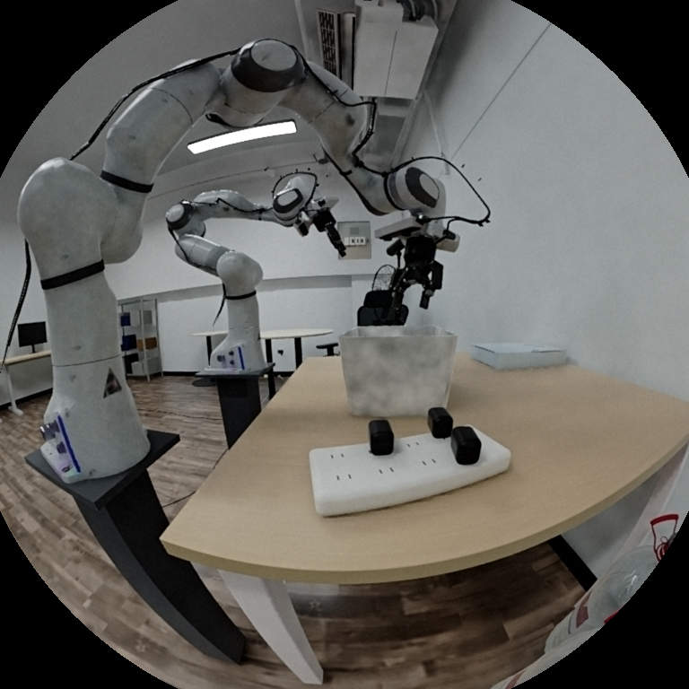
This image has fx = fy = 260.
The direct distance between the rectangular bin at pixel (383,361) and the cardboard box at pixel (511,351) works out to sixty centimetres.
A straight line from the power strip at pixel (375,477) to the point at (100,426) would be thirty-three centimetres long.
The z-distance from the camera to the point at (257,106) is twenty-seven centimetres.
